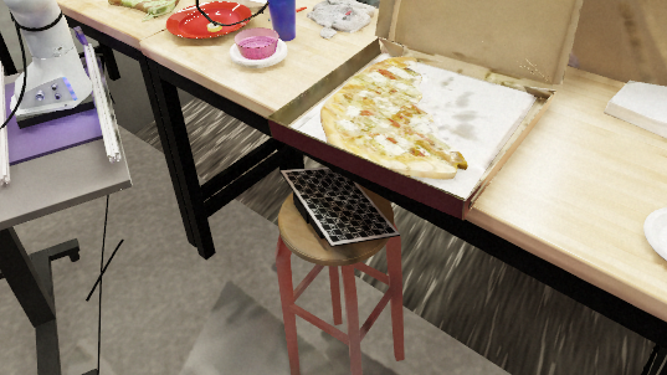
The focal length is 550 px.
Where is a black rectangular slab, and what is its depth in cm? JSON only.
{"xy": [339, 220], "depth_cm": 134.2}
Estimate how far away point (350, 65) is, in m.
1.382
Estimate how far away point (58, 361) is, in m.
1.716
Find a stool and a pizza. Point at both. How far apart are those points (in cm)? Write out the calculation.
Stool: at (294, 242), depth ≈ 135.3 cm
Pizza: at (368, 113), depth ≈ 122.6 cm
Offset in the image plane ≈ 36.3 cm
Depth offset = 135.3 - 122.6 = 12.7 cm
Total distance = √(offset in the image plane² + depth offset²) = √(36.3² + 12.7²) = 38.5 cm
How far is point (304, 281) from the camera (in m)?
1.601
